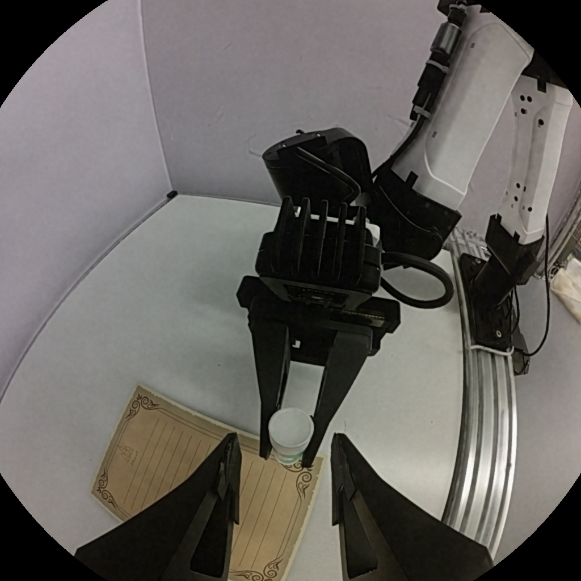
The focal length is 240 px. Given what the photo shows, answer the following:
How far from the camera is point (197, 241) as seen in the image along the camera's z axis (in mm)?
431

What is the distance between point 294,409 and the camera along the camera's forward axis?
9.3 centimetres

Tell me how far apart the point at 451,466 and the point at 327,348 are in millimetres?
225

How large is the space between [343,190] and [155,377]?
0.964ft

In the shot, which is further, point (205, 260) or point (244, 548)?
point (205, 260)

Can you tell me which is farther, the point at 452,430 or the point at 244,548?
the point at 452,430

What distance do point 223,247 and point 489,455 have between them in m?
0.520

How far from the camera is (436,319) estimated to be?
12.13 inches

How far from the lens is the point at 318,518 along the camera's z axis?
154 millimetres

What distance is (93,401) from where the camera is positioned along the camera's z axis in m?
0.219

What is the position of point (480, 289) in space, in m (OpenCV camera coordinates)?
(0.302, -0.001, 0.292)

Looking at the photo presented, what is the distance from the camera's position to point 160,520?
0.030 meters

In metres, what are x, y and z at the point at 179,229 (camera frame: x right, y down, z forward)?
(-0.241, -0.132, 0.463)

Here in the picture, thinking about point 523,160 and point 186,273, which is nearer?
point 523,160

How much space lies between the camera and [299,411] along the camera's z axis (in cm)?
9.3

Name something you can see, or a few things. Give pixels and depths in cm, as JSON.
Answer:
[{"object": "glue stick", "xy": [285, 431], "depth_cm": 8.6}]

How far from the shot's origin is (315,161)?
112 millimetres

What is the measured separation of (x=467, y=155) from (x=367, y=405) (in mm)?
262
